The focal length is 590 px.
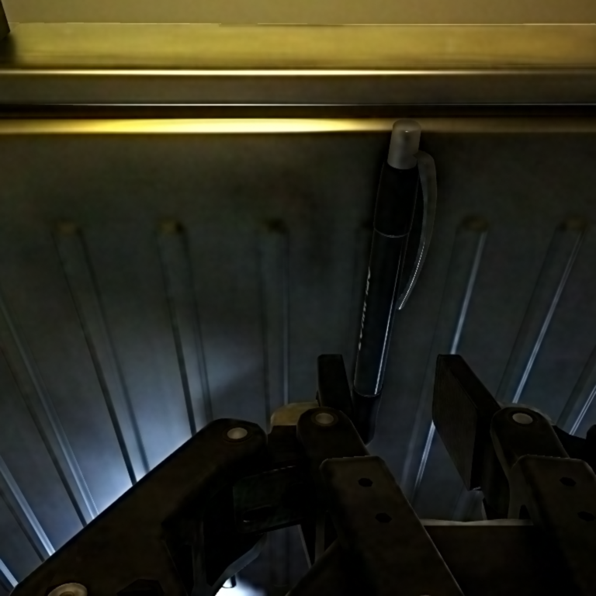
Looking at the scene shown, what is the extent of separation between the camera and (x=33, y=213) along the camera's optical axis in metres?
0.161

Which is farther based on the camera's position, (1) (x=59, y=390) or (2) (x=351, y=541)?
(1) (x=59, y=390)

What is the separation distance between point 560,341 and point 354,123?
4.33 inches

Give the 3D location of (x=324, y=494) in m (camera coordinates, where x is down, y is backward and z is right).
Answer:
(0.033, -0.100, 0.005)

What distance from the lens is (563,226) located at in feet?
0.556

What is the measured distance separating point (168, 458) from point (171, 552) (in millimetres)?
19

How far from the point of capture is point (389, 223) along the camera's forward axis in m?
0.157

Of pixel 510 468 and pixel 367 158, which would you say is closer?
pixel 510 468

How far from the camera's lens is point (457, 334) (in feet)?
0.647

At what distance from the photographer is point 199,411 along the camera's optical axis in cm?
21.9

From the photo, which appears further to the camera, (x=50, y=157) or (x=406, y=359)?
(x=406, y=359)

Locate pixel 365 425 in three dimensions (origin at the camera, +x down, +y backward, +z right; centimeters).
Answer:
(4.6, -21.5, 2.5)

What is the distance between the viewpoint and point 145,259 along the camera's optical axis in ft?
0.566

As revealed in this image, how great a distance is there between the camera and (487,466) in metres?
0.134

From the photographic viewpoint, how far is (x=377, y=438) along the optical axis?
23.6cm

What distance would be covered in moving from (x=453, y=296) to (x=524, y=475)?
0.089 metres

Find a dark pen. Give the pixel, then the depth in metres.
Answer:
(380, 309), 0.177 metres

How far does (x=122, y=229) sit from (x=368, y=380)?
0.304 ft
